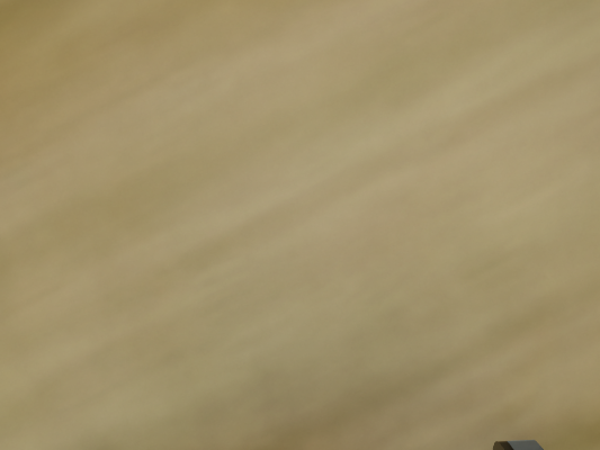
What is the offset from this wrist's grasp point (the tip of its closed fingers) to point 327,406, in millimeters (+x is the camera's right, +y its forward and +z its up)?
(13, 37, 7)

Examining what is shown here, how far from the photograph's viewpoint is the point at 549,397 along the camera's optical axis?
186mm

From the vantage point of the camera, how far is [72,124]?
6.93 inches

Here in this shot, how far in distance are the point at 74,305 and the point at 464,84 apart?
0.347 ft

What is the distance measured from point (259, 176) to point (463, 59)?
0.181 ft

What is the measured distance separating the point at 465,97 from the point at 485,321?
2.12 inches

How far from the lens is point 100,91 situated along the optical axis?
0.18m

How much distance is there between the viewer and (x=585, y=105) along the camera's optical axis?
0.18 meters

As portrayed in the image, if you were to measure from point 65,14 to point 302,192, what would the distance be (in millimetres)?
69

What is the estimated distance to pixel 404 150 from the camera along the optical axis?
0.18 m

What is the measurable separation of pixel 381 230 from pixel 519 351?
0.147 feet

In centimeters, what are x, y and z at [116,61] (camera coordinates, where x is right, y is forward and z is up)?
(-4.3, 17.6, 3.8)

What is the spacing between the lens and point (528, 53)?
0.18 metres

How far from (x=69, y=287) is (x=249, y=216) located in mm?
46

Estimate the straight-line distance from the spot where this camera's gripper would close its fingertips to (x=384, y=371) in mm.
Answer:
48

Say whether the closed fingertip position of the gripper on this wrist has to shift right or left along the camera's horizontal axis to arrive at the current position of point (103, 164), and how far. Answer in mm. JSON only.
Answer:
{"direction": "left", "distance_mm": 39}

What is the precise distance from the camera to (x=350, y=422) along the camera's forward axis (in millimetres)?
184

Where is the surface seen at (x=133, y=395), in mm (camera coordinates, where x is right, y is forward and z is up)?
(-40, 181, -41)

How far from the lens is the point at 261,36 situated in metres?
0.18

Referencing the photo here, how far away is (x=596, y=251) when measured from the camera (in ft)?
0.60

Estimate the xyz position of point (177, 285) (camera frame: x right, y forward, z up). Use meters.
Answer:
(-0.029, 0.180, -0.014)
